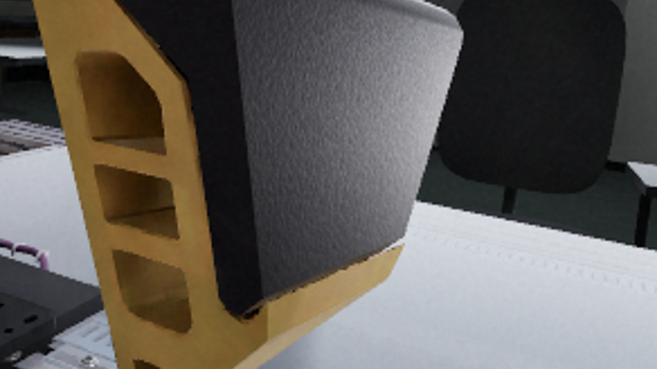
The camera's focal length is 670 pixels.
**Question:** please estimate depth for pixel (613,102)
**Answer:** 184.3 centimeters

**Question:** Distance between pixel (523,100) and pixel (129,219) please
**Answer:** 191.7 centimeters

**Question:** Roughly how far is pixel (313,7) from pixel (397,79) in the actual scene?
**Answer:** 2.3 centimeters

**Question:** Pixel (523,100) nearer to the lens than pixel (129,219)? Reply YES or NO.
**Answer:** NO

**Question:** Kindly provide the distance between pixel (178,280) and pixel (613,102).
**Answer:** 193.3 centimeters

